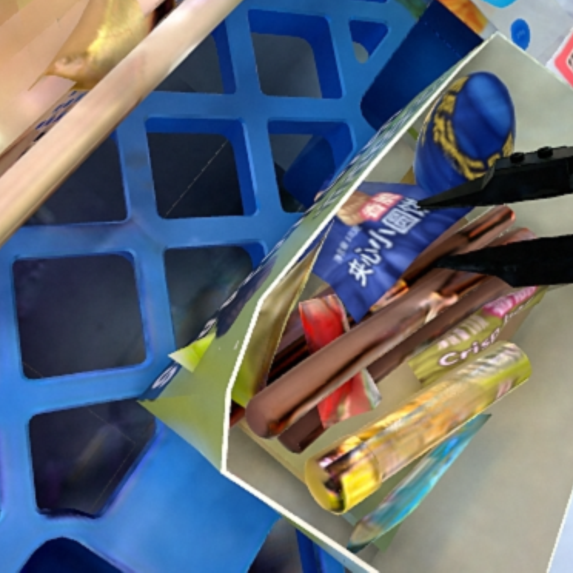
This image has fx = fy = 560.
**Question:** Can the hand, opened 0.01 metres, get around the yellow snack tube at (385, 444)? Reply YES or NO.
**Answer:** NO

